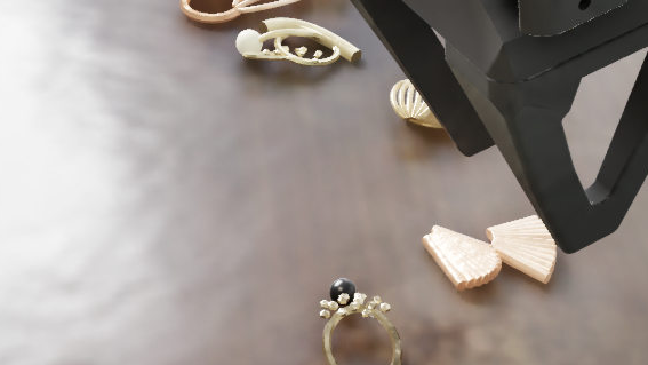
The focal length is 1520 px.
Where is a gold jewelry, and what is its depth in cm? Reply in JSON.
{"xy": [279, 31], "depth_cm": 43.6}
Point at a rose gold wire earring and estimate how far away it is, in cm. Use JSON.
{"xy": [246, 2], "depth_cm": 45.4}
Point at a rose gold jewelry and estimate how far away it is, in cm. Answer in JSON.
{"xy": [233, 13], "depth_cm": 45.3}
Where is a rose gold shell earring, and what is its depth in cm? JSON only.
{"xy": [482, 263], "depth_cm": 36.6}
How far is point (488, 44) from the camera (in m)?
0.267
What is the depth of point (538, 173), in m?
0.304
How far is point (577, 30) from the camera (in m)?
0.268
